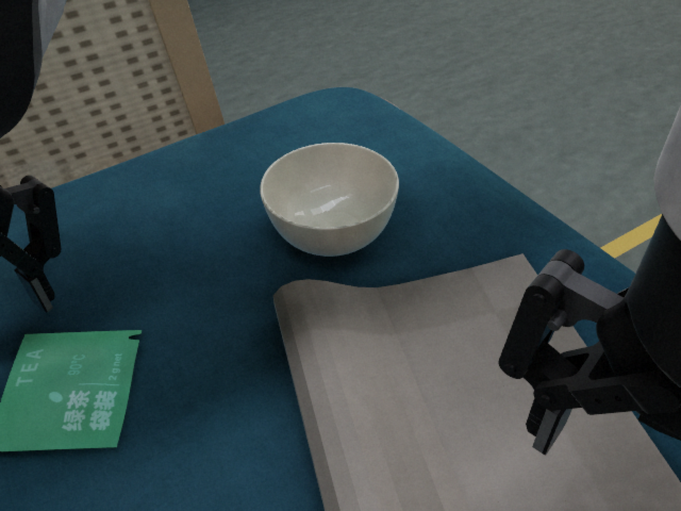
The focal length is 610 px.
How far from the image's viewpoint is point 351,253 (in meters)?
0.54

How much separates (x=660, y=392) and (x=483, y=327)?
0.868 feet

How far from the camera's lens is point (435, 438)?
39.7 centimetres

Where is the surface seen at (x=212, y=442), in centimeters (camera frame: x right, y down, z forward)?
(-8.7, 12.7, 41.2)

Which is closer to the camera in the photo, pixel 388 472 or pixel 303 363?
pixel 388 472

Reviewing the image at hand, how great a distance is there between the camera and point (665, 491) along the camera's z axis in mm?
367

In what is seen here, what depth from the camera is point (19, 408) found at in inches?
16.86

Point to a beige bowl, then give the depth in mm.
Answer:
[319, 199], 571 mm

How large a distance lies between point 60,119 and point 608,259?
578 millimetres

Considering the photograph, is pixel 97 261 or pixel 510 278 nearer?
pixel 510 278

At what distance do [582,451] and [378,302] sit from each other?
179 mm

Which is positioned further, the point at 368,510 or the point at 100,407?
the point at 100,407

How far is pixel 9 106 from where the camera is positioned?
0.23 meters

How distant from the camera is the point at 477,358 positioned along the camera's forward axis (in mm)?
444

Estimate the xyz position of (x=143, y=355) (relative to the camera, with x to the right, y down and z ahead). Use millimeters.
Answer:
(-152, 77, 467)

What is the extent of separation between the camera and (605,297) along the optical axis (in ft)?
0.71

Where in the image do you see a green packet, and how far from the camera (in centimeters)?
(94, 380), 44.4 centimeters

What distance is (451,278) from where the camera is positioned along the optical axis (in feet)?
1.64

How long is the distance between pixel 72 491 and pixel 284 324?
175 millimetres
